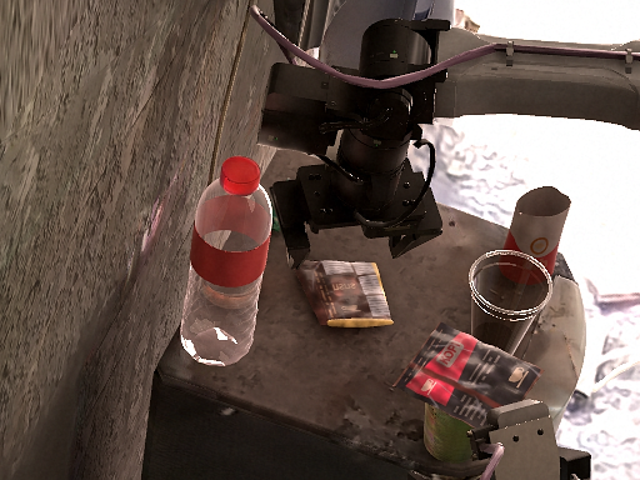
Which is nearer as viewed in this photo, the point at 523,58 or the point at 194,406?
the point at 523,58

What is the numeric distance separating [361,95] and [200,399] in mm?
335

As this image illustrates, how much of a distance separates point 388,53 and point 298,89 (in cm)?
8.7

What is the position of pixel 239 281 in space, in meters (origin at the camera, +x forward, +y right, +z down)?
(2.075, -0.068, 0.035)

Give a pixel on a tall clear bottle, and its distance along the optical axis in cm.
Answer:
[225, 303], 209.6 cm

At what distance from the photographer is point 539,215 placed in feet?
7.477

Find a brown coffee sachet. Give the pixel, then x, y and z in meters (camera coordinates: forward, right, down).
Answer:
(340,304), at (2.225, 0.019, 0.058)

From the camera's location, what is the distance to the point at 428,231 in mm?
2152

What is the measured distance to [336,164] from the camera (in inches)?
81.86

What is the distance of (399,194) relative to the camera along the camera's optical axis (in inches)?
84.26

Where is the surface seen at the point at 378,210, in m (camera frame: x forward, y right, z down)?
(2.117, 0.050, -0.025)

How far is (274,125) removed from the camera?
204.1 cm

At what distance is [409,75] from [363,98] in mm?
55

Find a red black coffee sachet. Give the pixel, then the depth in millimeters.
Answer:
[475, 388], 2074 millimeters

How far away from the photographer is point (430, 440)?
212.2 cm

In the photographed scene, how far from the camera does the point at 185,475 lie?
224.3 cm

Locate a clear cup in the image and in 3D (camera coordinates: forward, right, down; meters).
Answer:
(515, 286), at (2.203, 0.174, 0.042)

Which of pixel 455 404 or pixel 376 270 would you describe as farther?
pixel 376 270

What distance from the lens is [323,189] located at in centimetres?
213.0

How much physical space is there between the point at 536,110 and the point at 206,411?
0.410 m

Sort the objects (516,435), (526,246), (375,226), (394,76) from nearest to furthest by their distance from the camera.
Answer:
(516,435) → (394,76) → (375,226) → (526,246)
